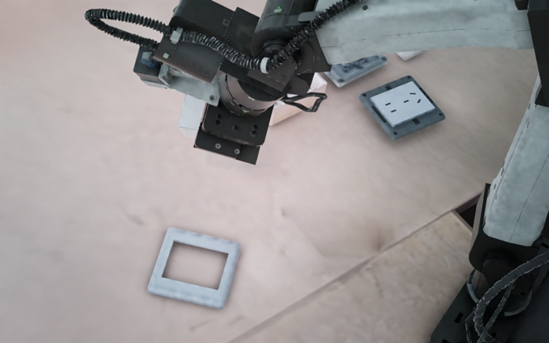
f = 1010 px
- the spot at pixel (489, 212) depth from viewpoint: 98.0 cm
- viewer distance to the socket module near (401, 100): 126.4 cm
- depth to the spot at pixel (149, 25): 88.9 cm
- additional distance the spot at pixel (183, 119) beyond the spot at pixel (215, 34): 20.3 cm
- est. distance the spot at pixel (183, 119) to the socket module near (401, 100): 30.9 cm
